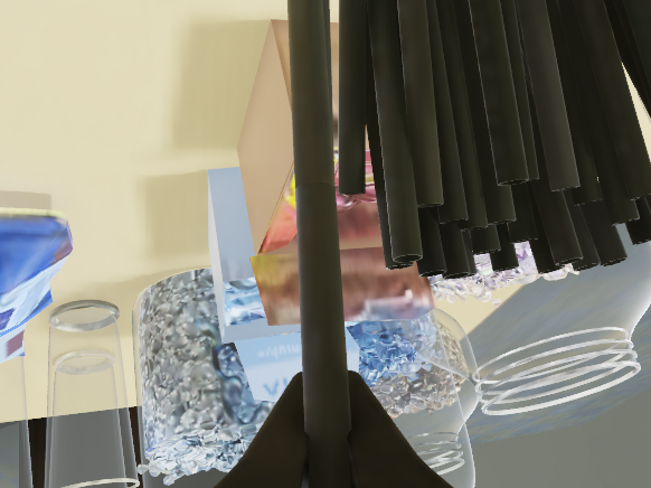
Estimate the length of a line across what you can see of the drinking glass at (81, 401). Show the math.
Actual size: about 6.0 cm
Opposite edges: (47, 401), (127, 401)
Apparent size = 127 - 47 = 80 px
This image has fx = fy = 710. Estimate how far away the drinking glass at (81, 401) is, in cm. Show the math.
Depth = focal length * actual size / apparent size = 710 * 6.0 / 80 = 53.2 cm
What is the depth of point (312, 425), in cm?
8.5
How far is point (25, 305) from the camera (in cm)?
44.8
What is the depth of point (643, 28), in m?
0.142
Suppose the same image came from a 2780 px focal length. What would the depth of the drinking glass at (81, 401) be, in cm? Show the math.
Depth = focal length * actual size / apparent size = 2780 * 6.0 / 80 = 208.5 cm
